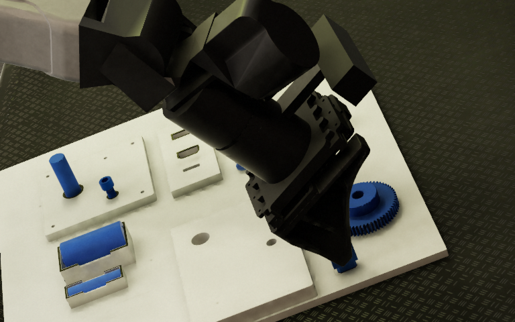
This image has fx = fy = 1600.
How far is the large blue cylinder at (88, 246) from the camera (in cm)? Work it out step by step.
Real span ≈ 5.9 cm
Endpoints: (61, 257), (123, 233)
Apparent span = sqrt((123 - 61)^2 + (257 - 233)^2) = 66 px
Distance = focal length * real span / apparent span = 1600 * 5.9 / 66 = 143.0 cm
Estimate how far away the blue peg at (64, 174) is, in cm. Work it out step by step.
Real span ≈ 4.5 cm
Endpoints: (54, 154), (75, 195)
Apparent span = sqrt((75 - 54)^2 + (195 - 154)^2) = 46 px
Distance = focal length * real span / apparent span = 1600 * 4.5 / 46 = 156.5 cm
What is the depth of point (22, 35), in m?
1.179
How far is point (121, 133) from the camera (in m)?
1.622
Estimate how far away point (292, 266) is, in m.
1.331
